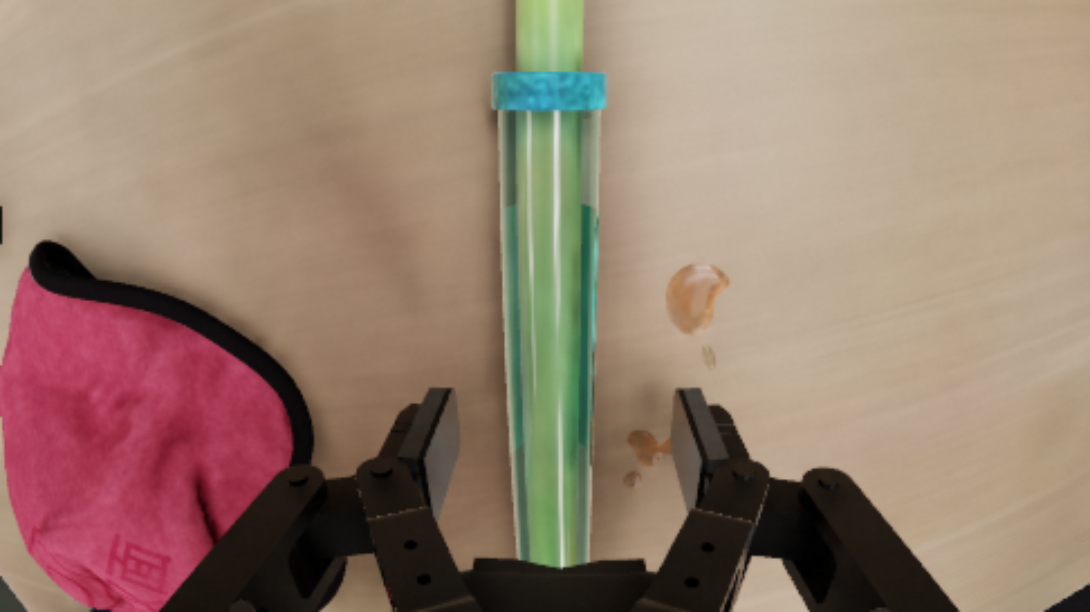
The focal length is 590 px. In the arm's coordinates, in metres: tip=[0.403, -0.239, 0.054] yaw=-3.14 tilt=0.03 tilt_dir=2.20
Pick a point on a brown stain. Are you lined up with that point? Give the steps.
Brown stain: pixel (696, 290)
Going straight down, the gripper lands at: (564, 412)
Offset right in the picture: about 0.043 m
Offset up in the picture: about 0.027 m
Picture right, in the arm's axes = (cos(yaw), sin(yaw)) = (cos(-3.14), sin(-3.14)) = (-1.000, -0.002)
Picture up, in the arm's axes = (-sin(yaw), cos(yaw)) = (0.002, -1.000)
Move = offset right * picture right + offset up * picture up = 0.043 * (-1.000, -0.002) + 0.027 * (0.002, -1.000) = (-0.043, -0.027) m
Goal = tip + move = (0.403, -0.239) + (-0.043, -0.027) = (0.360, -0.266) m
Distance to move = sqrt((-0.043)^2 + (-0.027)^2) = 0.051 m
Lined up (within 0.02 m)? 0.051 >= 0.02, so no
